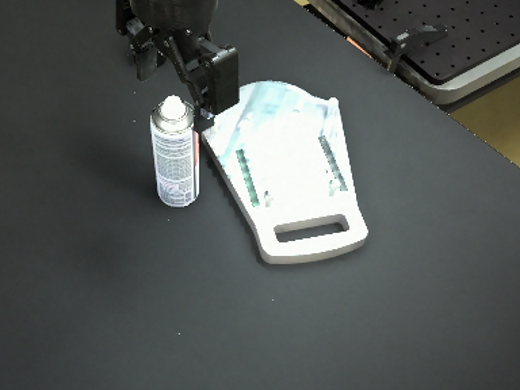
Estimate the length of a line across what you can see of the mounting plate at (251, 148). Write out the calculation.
True size ≈ 15.9 cm
Opposite edges: (227, 185), (347, 157)
Size in pixels = √((347 − 227)² + (185 − 157)²) = 123 px
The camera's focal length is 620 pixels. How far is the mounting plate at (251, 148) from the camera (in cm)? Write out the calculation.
Distance from the camera = focal length × true size / size in pixels = 620 × 15.9 / 123 = 80.1 cm
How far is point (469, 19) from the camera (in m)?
0.937
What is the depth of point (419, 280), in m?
0.707
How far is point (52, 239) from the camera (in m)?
0.758
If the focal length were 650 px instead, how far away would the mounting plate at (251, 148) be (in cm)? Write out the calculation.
Distance from the camera = focal length × true size / size in pixels = 650 × 15.9 / 123 = 84.0 cm
